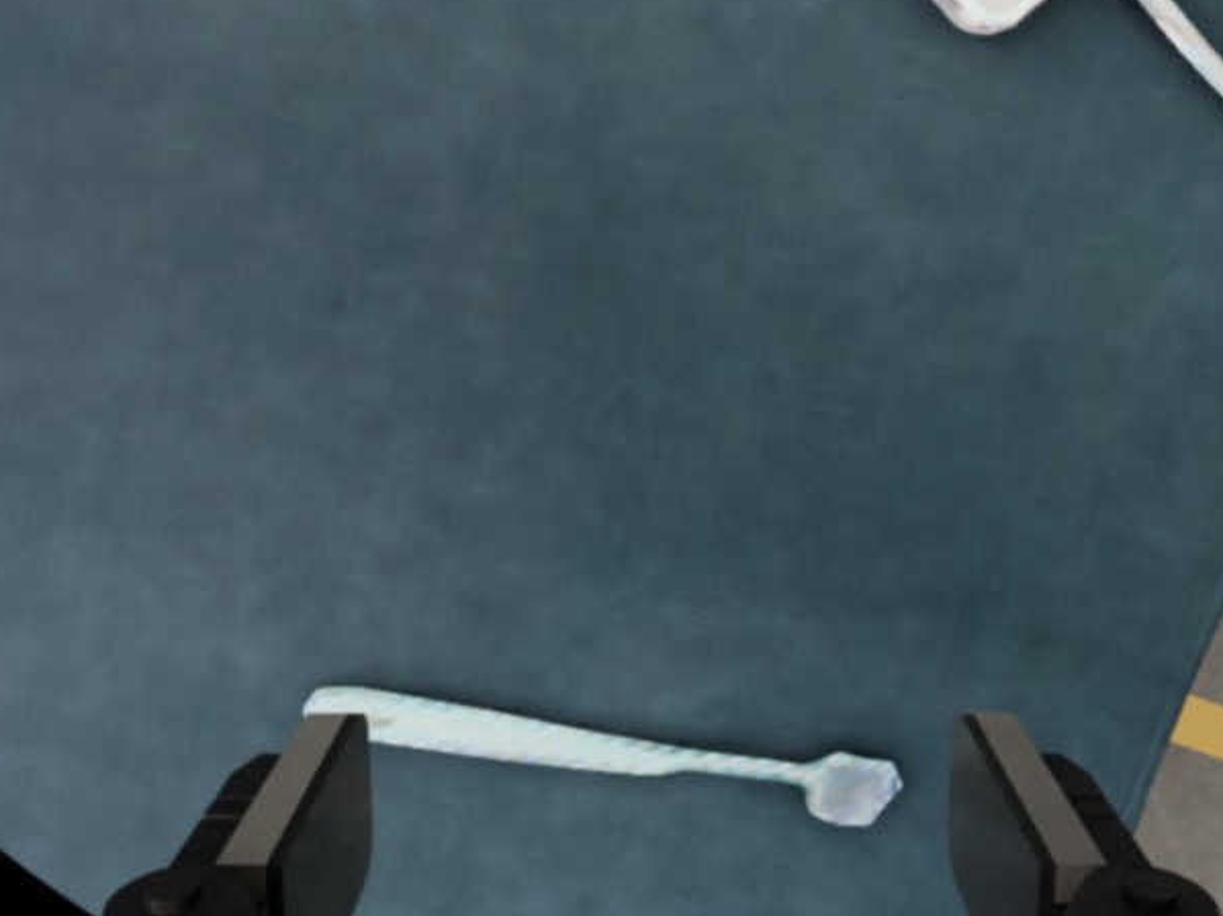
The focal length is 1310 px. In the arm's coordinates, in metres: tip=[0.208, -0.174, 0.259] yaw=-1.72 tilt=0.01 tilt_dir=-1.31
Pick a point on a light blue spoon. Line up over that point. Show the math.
Light blue spoon: pixel (414, 720)
Where the gripper would land: (651, 392)
Error right in the image ≈ -0.079 m
Error up in the image ≈ -0.108 m
Image right, in the arm's axes = (cos(yaw), sin(yaw)) = (cos(-1.72), sin(-1.72)) = (-0.149, -0.989)
Image up, in the arm's axes = (-sin(yaw), cos(yaw)) = (0.989, -0.149)
Move = error right · image right + error up · image up = -0.079 · (-0.149, -0.989) + (-0.108) · (0.989, -0.149) = (-0.095, 0.094) m
New position = tip + move = (0.208, -0.174) + (-0.095, 0.094) = (0.113, -0.080) m
Length of the move = √((-0.095)² + 0.094²) = 0.134 m
Lined up already (within 0.02 m)? 0.134 ≥ 0.02, so no
